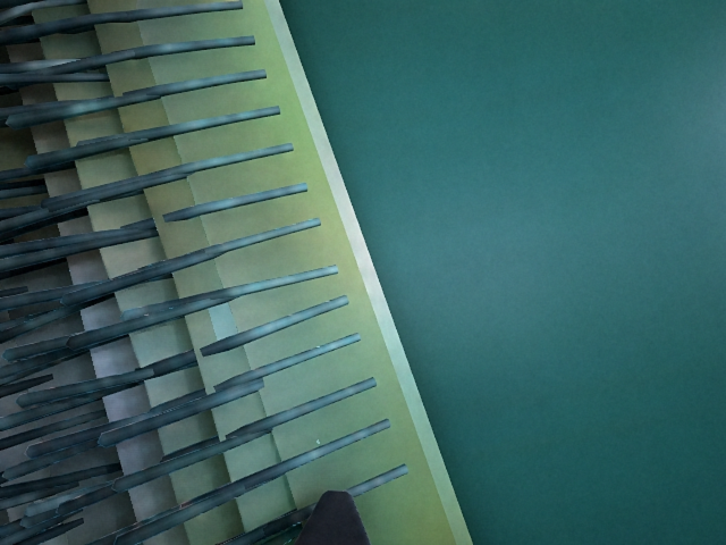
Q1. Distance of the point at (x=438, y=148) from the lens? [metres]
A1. 0.131

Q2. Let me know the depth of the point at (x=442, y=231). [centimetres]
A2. 12.8

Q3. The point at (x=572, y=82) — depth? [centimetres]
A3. 13.4

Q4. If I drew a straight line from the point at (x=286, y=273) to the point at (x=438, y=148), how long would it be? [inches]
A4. 1.7

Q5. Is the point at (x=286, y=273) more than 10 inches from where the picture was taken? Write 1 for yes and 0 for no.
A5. 0

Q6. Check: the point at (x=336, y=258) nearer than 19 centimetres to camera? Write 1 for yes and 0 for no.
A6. 1

